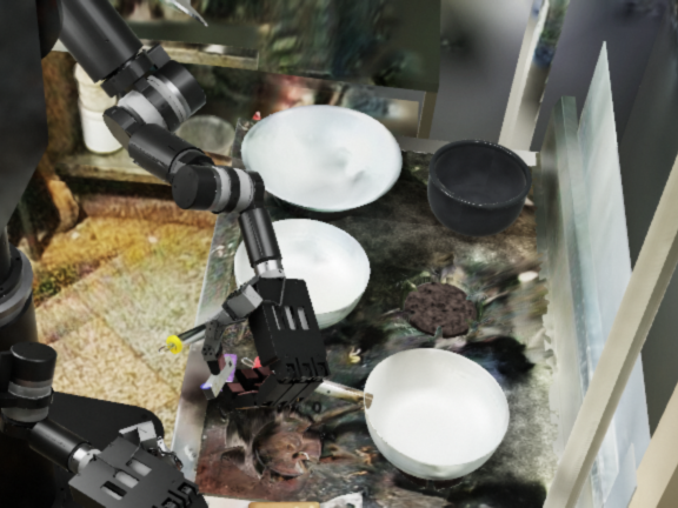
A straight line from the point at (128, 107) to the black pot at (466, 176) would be 0.79 m long.
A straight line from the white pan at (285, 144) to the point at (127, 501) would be 1.03 m long.
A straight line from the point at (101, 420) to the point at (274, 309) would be 0.79 m long.
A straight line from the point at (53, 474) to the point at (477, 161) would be 1.06 m long.
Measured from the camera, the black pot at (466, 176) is 2.51 m away.
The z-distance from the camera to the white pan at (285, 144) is 2.49 m.
